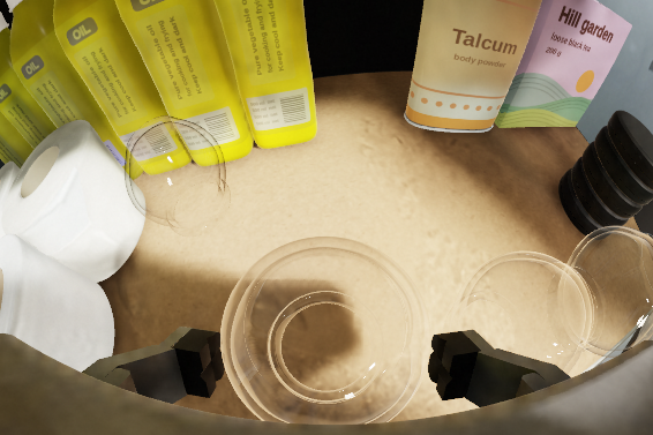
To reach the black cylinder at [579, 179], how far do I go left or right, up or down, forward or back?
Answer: 22.2 cm to the right, 7.5 cm up and 9.4 cm forward in the hand's frame.
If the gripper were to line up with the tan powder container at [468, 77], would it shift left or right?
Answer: It's right for the tan powder container.
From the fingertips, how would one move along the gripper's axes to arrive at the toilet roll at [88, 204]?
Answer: To get to the toilet roll at [88, 204]: 16.4 cm to the left, 5.2 cm up and 5.8 cm forward.
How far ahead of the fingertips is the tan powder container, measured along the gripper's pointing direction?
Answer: Around 11.9 cm to go.
